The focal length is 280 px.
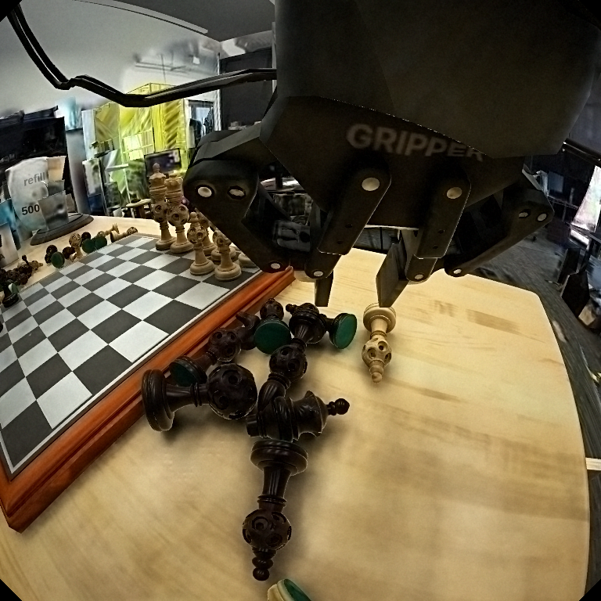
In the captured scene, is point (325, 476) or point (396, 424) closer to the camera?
point (325, 476)

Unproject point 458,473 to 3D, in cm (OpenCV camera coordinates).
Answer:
(9.0, 9.8, 12.2)

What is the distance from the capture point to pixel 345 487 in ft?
0.41

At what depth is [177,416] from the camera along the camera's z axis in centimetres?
16.3

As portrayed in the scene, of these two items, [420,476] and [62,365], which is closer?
[420,476]

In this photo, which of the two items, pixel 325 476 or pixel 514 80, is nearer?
pixel 514 80

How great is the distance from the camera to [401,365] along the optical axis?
0.661ft

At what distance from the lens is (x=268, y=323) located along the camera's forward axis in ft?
0.67

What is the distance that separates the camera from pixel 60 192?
58.9 centimetres

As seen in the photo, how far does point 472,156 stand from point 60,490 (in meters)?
0.25

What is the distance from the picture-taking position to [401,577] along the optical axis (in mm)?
78

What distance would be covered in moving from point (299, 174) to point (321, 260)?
0.139 ft

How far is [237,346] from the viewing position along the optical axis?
20.3cm

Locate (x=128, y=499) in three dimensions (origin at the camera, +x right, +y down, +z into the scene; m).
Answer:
(-0.095, 0.110, 0.108)

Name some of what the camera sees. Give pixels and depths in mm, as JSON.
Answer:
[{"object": "dark pawn", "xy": [268, 538], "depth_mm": 88}, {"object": "dark chessman", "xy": [281, 368], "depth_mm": 178}]

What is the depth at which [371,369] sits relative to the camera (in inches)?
7.35

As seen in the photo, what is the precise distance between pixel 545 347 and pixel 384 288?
208mm

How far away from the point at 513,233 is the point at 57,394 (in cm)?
28.0
